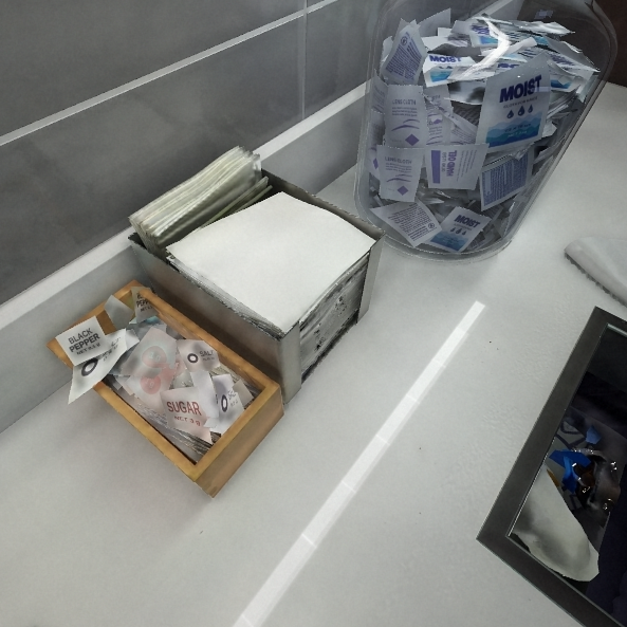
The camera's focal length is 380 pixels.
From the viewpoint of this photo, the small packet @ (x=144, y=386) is 295 mm away.
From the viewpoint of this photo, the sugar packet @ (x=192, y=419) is 279 mm away.
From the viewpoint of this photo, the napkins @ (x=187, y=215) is 318 mm away.
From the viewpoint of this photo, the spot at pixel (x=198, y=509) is 294 mm away.
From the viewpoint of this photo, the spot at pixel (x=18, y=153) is 244 mm away.
